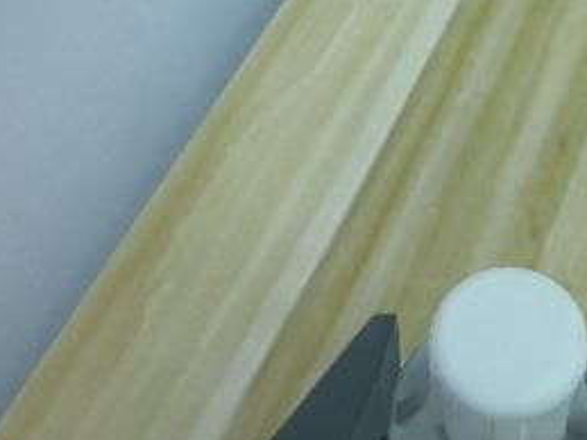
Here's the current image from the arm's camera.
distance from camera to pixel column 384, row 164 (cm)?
26.5 cm

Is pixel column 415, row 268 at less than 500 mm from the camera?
yes

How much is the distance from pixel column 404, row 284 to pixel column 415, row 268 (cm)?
0.6 cm

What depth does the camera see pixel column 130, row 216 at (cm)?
31.7 cm

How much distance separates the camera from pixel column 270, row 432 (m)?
0.231 m

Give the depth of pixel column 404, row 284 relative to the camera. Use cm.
24.4 cm

